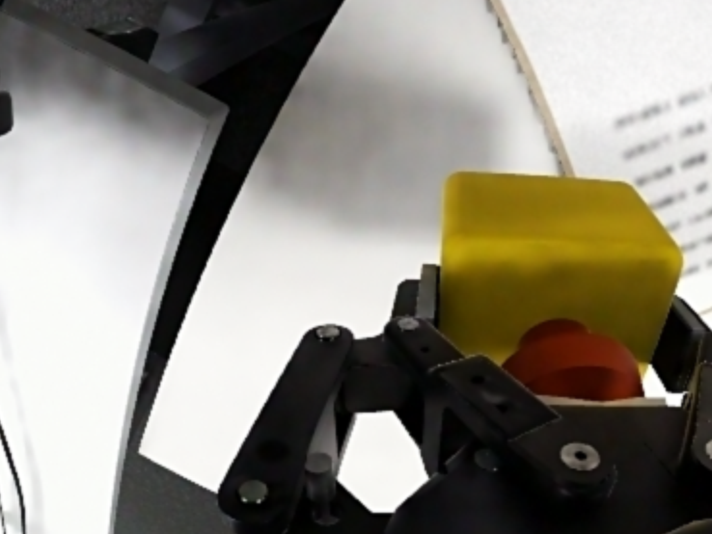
From this vantage point, how far off is pixel <45, 170>?
9.0 inches
From this vantage point, how far off is pixel <614, 270>?
4.7 inches
From this vantage point, how far off is pixel <31, 502>?
20.2 inches
From this vantage point, how far off is pixel <47, 106>?
8.2 inches
From this vantage point, how far off is pixel <707, 53>?
6.2 inches
From this vantage point, how far off is pixel <20, 184>?
9.4 inches
Find the depth of pixel <161, 240>.
9.4 inches
If you measured straight from pixel <20, 184> to pixel <161, 240> with a ruler, what would you get?
3.9 inches
